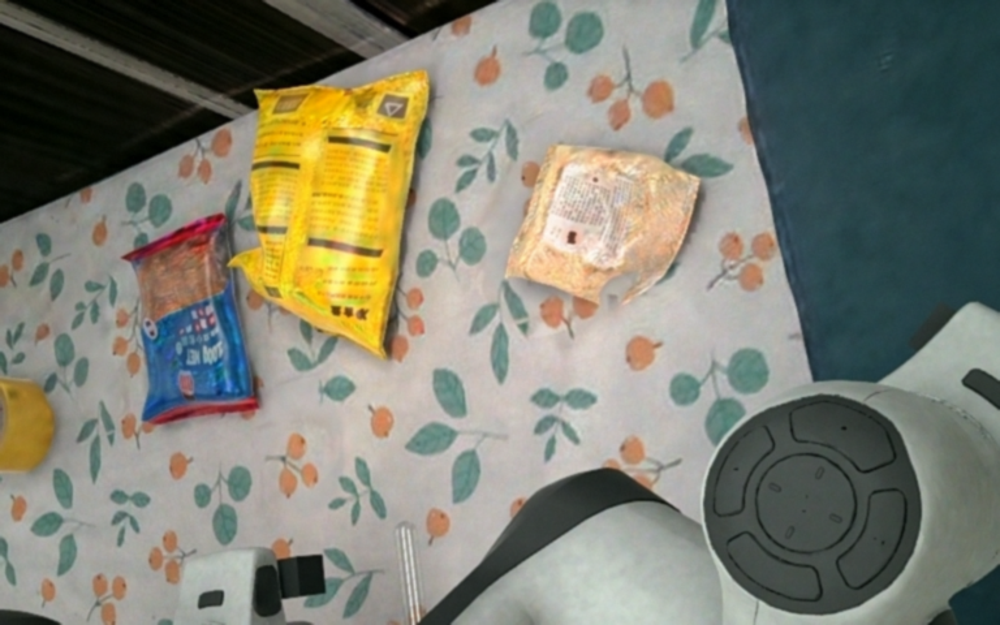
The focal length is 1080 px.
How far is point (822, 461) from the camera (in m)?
0.347
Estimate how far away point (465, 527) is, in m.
0.847
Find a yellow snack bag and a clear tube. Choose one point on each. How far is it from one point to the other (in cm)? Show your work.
Yellow snack bag: pixel (307, 163), depth ≈ 89.8 cm
Clear tube: pixel (408, 573), depth ≈ 84.6 cm
Gap across the image ≈ 33.9 cm
Depth gap = 89.8 - 84.6 = 5.2 cm
Straight-line distance = sqrt(gap across the image^2 + depth gap^2) = sqrt(33.9^2 + 5.2^2) = 34.3 cm
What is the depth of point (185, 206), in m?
1.060
